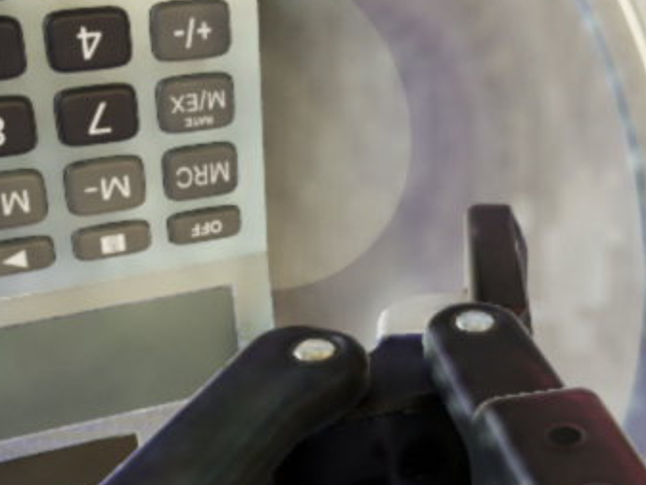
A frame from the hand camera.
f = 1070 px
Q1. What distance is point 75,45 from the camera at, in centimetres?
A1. 19.0 cm.

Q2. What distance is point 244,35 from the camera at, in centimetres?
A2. 20.1 cm.

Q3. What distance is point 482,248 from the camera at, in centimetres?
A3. 14.7 cm.

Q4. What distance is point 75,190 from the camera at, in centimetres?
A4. 20.2 cm.

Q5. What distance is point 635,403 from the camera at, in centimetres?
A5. 15.2 cm.

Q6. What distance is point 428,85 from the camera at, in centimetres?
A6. 22.1 cm.

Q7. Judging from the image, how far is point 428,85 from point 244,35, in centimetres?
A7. ~4.2 cm

